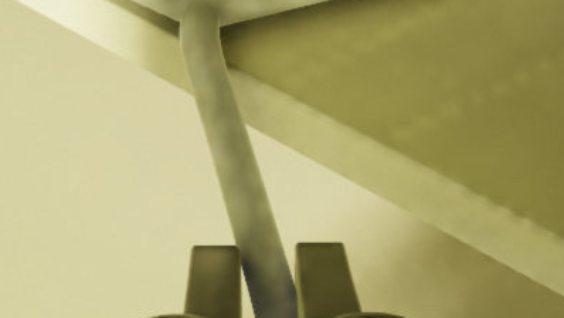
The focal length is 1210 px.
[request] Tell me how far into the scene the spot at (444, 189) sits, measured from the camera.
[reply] about 191 millimeters
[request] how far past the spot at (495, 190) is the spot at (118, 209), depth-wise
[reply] about 226 millimeters
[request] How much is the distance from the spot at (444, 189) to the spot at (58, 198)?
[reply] about 247 millimeters
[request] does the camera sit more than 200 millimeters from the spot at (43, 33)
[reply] yes
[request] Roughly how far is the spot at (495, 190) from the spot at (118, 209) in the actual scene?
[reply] about 243 millimeters
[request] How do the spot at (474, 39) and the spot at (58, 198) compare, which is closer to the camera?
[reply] the spot at (474, 39)
